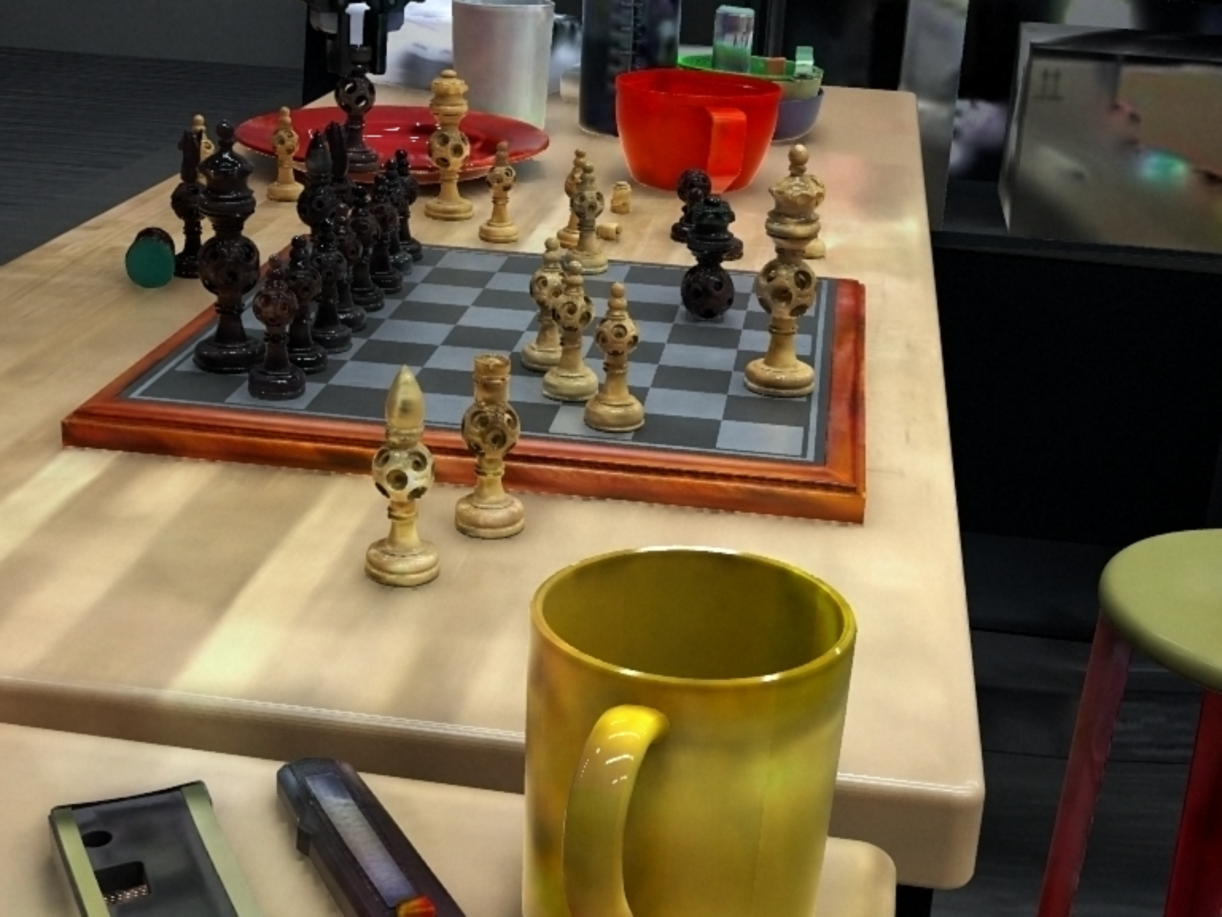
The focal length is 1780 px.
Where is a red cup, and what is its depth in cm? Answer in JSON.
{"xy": [731, 139], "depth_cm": 138.0}
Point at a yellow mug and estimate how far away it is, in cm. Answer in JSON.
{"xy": [664, 704], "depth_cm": 43.7}
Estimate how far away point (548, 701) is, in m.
0.460
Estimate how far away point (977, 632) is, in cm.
270.2
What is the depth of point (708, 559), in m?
0.512
